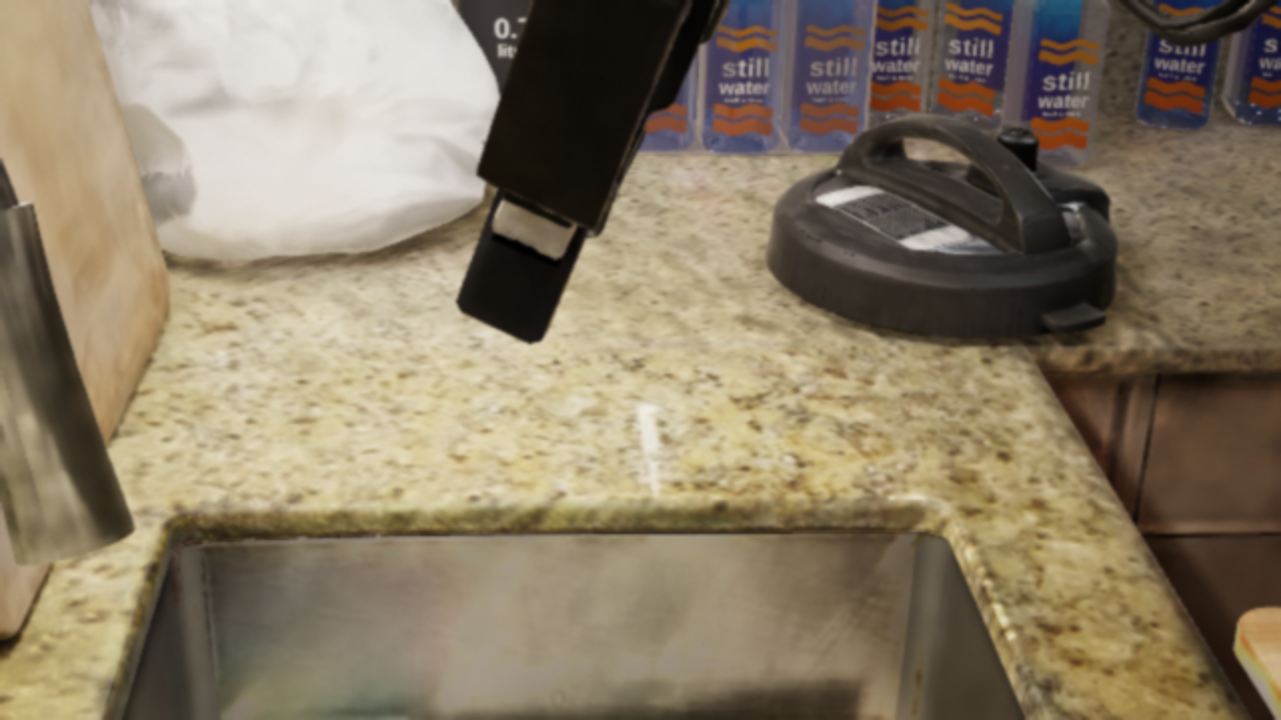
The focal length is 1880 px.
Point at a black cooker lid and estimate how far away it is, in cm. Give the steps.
Location: (943, 249)
Edges: (778, 196), (1116, 261)
Apparent size = √((1116 − 778)² + (261 − 196)²) = 344 px
Physical size ≈ 21.6 cm
Distance = focal length × physical size ÷ apparent size = 1880 × 21.6 ÷ 344 = 118.0 cm
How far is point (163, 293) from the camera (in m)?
1.118
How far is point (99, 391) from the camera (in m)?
0.976
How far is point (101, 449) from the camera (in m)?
0.467
